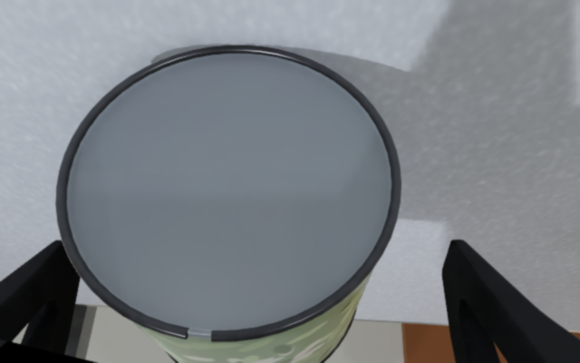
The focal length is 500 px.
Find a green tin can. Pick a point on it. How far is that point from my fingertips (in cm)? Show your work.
Where the fingertips would meet: at (260, 255), depth ≈ 13.5 cm
Green tin can: at (283, 152), depth ≈ 11.4 cm
Forward = object depth - fingertip depth = 11.4 - 13.5 = -2.1 cm
Right of the fingertips ≈ 0.6 cm
Down from the fingertips ≈ -2.6 cm
Total distance = √(forward² + right² + down²) = √((-2.1)² + 0.6² + (-2.6)²) = 3.4 cm
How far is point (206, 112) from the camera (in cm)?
11.9
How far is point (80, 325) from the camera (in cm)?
61.1
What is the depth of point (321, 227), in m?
0.105
